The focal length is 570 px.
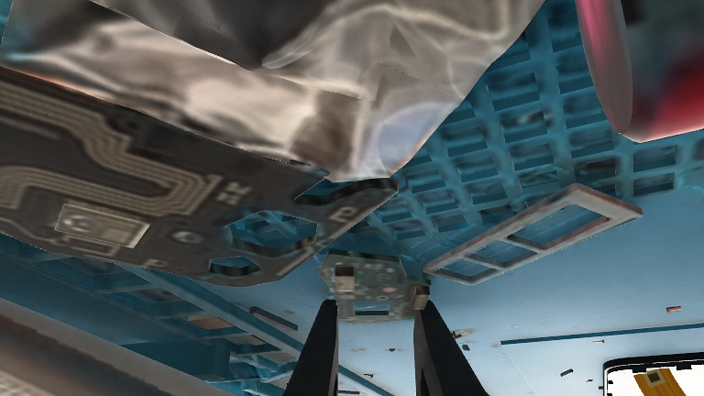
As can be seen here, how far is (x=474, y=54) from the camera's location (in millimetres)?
59

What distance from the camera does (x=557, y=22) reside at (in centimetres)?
6.1

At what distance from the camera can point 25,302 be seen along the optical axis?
0.140 metres

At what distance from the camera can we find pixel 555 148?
0.080 m

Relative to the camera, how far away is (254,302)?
138 millimetres

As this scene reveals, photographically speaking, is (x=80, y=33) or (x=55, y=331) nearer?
(x=80, y=33)

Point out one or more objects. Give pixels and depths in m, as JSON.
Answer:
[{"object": "small green board", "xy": [362, 273], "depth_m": 0.109}]

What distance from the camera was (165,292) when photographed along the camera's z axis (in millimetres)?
133

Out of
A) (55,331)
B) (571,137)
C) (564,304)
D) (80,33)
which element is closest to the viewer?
(80,33)

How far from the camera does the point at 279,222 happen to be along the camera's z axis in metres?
0.100

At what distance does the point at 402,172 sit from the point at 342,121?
0.058 feet

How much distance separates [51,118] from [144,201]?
0.021 meters

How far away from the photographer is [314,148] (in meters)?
0.076

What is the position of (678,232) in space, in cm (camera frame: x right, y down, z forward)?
(5.9, 0.6, 10.2)

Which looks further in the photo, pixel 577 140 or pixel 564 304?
pixel 564 304

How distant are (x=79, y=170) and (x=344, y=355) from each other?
12.2 cm

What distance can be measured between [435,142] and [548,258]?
0.048 meters

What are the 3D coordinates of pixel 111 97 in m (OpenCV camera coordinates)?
(-0.027, -0.011, 0.063)
